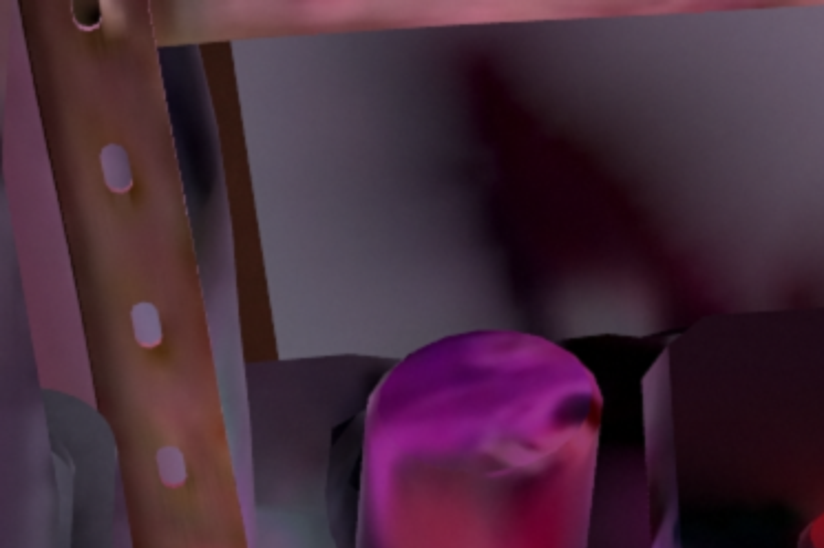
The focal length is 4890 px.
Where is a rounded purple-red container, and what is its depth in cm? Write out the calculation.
Location: (520, 458)
Edge pixels: (360, 496), (589, 521)
Span in the image = sqrt((589 - 360)**2 + (521 - 496)**2) = 230 px
Physical span ~ 7.7 cm
Depth = focal length * physical span / span in the image = 4890 * 7.7 / 230 = 163.7 cm
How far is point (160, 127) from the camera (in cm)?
126.7
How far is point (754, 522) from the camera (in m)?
1.55
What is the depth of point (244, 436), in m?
1.66
